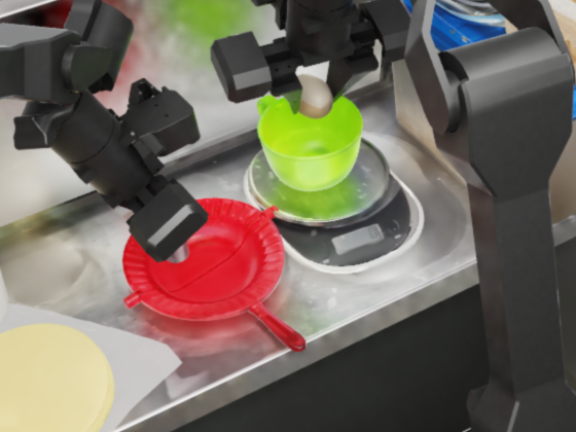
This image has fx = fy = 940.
### Which is closer to the camera if you compare the yellow dough round @ (27, 398) and the red dough press @ (226, 246)?
The yellow dough round

### What depth does the camera see the surface at (97, 130) at? (in cm) No need to be exact.
Around 78 centimetres

### What's the distance to the surface at (10, 430) from the camera position? (in cm) No need to be exact.
Around 82 centimetres

### Please give distance of the red dough press @ (226, 246) from the yellow dough round @ (27, 398). (in cm) No need to be exact.
Around 26 centimetres

